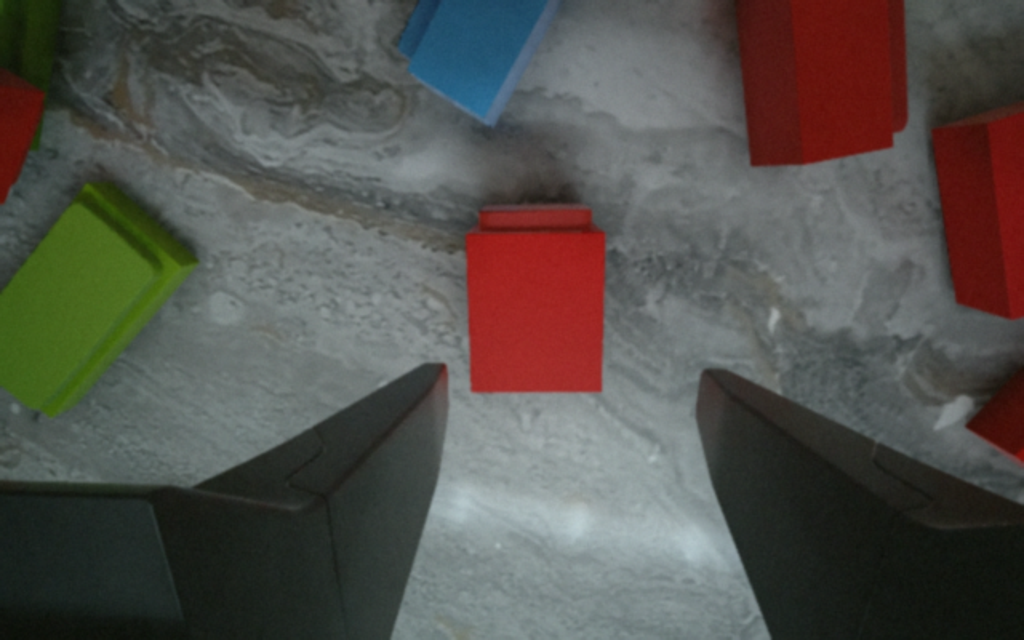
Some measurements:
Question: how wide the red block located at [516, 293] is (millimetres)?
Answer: Looks like 32 millimeters.

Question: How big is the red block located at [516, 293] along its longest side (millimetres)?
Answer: 44 millimeters.

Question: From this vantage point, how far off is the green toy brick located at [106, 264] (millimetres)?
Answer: I'd estimate 155 millimeters.

